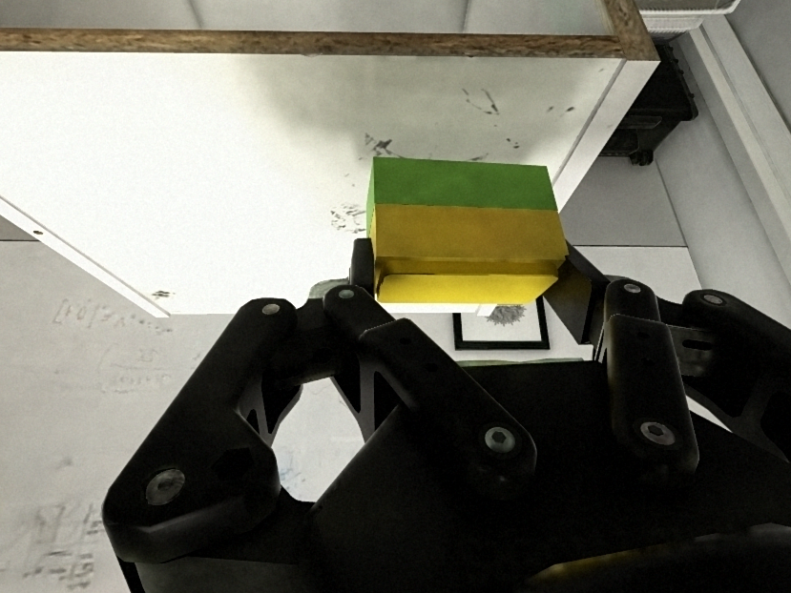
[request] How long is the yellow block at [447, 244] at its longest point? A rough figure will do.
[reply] approx. 6 centimeters
